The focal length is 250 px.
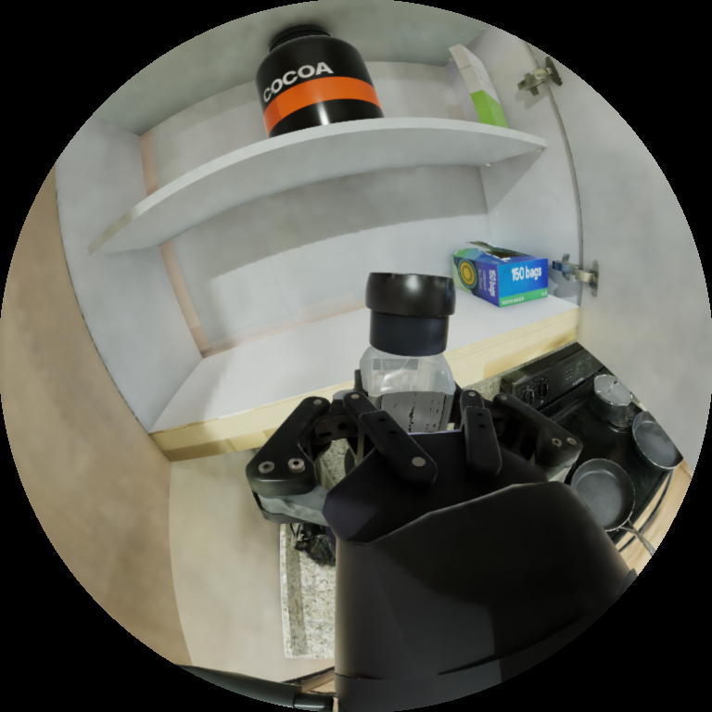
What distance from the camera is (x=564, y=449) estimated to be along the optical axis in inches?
2.81

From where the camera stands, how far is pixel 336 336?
434 mm

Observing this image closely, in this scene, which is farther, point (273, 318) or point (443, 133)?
point (273, 318)

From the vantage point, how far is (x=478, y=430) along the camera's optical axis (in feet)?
0.275

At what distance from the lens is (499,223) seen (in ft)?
1.511

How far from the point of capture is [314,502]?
7.0 centimetres

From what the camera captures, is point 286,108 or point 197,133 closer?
point 286,108

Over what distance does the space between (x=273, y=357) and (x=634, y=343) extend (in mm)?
584

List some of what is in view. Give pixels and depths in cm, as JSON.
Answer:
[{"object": "pot", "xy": [612, 413], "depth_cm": 58.6}, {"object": "black frying pan", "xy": [604, 481], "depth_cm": 43.7}, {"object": "blue box", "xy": [506, 287], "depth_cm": 36.5}]

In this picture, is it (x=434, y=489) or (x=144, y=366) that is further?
(x=144, y=366)

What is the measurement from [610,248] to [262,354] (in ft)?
2.035

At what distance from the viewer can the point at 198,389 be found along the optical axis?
0.377 metres

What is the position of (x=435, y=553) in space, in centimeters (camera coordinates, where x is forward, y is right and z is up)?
(3.0, 1.3, -3.3)

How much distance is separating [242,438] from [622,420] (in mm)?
1323

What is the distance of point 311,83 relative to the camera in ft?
0.591

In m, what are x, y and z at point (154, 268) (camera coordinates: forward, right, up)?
(0.374, -0.425, 0.185)

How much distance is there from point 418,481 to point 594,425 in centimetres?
115.2

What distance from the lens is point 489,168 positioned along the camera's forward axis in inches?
15.51
